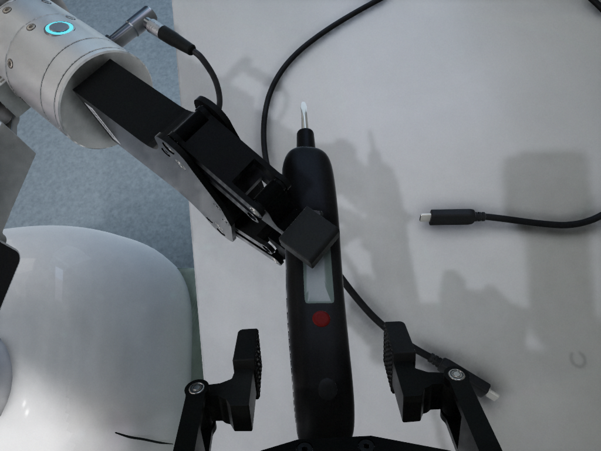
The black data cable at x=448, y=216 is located 174 mm from the end effector's fingertips.
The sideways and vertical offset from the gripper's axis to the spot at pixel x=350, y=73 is 35 mm to the right and 75 mm up.
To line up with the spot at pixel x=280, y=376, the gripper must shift left.
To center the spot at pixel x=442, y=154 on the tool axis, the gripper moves 101 mm to the right and 23 mm up.
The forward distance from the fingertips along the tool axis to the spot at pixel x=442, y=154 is 194 mm.
